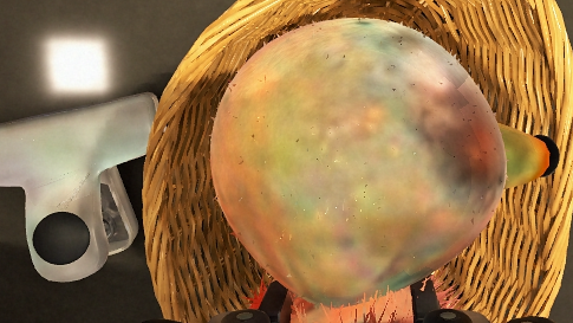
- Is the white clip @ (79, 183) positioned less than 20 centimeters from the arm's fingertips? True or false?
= true
